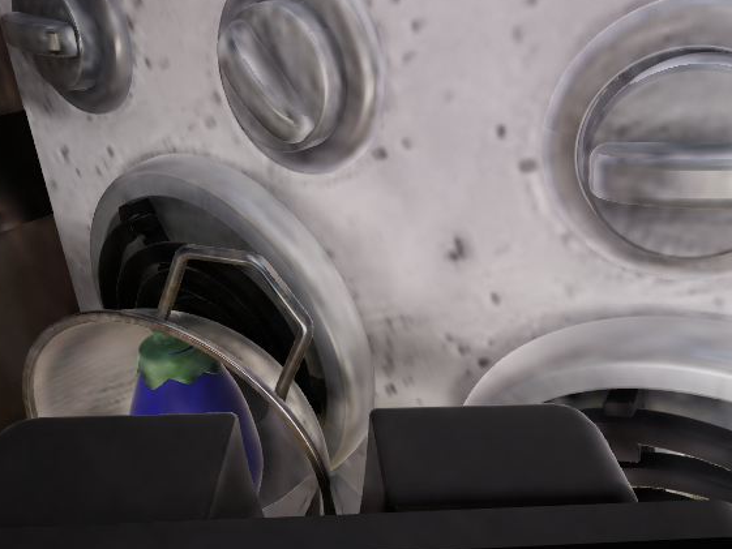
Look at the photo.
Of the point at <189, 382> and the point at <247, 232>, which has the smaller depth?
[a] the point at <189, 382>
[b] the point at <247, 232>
[a] the point at <189, 382>
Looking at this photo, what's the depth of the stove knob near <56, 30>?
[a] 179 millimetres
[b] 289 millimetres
[a] 179 millimetres
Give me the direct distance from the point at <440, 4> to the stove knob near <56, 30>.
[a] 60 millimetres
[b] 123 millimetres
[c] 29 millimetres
[b] 123 millimetres
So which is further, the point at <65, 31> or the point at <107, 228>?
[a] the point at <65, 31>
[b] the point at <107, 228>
[b] the point at <107, 228>
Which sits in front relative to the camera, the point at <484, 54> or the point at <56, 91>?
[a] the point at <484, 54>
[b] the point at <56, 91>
[a] the point at <484, 54>
